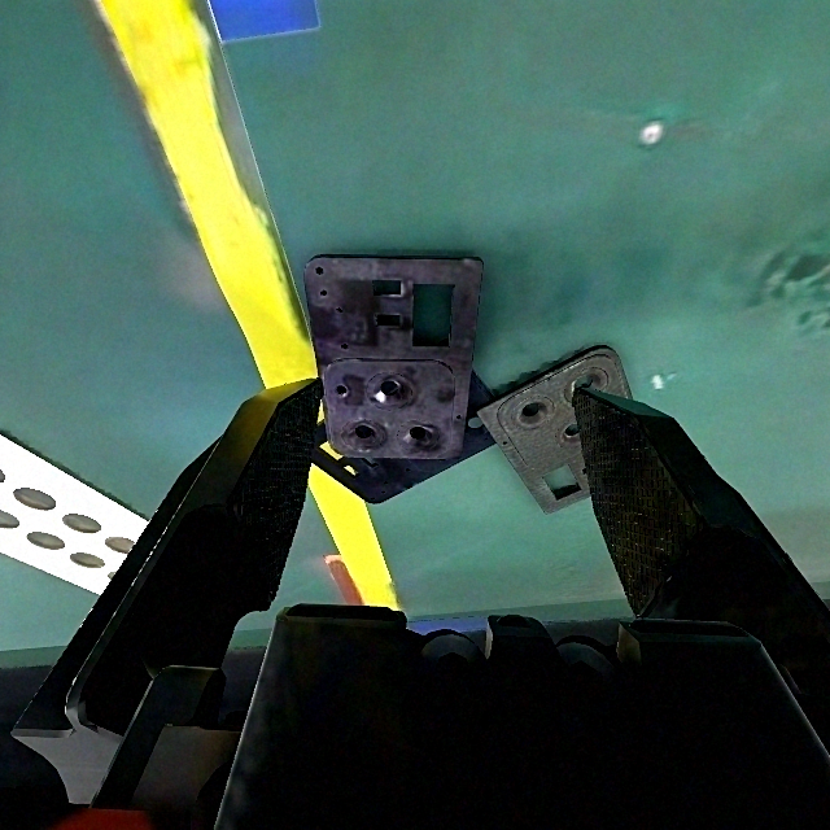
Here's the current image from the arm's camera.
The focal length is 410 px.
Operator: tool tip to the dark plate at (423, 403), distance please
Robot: Approximately 3.3 centimeters.
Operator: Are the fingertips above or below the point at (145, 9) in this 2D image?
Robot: Below.
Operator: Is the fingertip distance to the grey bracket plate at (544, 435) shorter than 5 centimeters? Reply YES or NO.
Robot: NO.
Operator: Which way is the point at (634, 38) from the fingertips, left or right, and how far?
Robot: Right by 3.9 centimeters.
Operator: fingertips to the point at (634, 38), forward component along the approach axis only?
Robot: Approximately 3.0 centimeters.
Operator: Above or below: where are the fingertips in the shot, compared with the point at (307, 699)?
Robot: Above.
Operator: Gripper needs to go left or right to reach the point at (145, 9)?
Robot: Left.
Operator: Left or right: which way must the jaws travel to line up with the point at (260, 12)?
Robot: Left.
